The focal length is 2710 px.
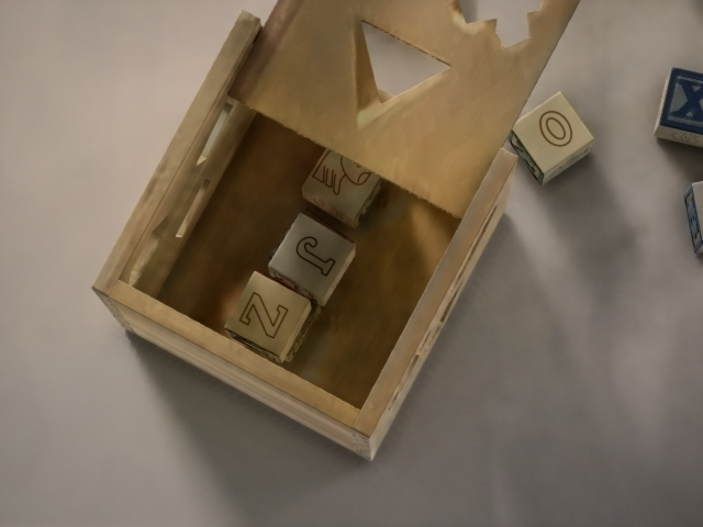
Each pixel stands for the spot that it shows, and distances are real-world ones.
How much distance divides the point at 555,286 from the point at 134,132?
222mm

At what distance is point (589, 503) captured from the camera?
4.307 ft

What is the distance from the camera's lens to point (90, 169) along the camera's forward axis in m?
1.340

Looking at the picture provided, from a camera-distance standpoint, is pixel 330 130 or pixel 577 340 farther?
pixel 577 340

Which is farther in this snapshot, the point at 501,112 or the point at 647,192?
the point at 647,192

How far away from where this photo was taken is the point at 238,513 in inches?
51.76

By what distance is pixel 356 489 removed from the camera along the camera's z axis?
1315 mm

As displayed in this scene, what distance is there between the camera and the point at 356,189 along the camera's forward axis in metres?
1.299

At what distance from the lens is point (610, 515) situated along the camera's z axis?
1.312 meters

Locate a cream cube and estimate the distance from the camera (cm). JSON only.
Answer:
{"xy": [556, 133], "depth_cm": 130.8}

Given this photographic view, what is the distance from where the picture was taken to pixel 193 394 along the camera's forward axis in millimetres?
1323

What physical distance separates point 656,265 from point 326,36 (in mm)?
223

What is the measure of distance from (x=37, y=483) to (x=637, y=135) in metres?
0.341

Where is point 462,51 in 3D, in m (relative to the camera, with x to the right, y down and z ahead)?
(0.050, -0.095, 1.211)

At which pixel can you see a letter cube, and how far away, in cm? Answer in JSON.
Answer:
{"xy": [322, 261], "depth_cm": 126.3}

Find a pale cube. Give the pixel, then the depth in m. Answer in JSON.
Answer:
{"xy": [280, 314], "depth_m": 1.260}

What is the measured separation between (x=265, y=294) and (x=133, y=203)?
11.1 cm

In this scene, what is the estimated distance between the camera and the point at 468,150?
120.5cm

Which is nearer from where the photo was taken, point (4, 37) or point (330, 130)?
point (330, 130)

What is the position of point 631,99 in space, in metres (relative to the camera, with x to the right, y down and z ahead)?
(0.138, -0.081, 1.341)
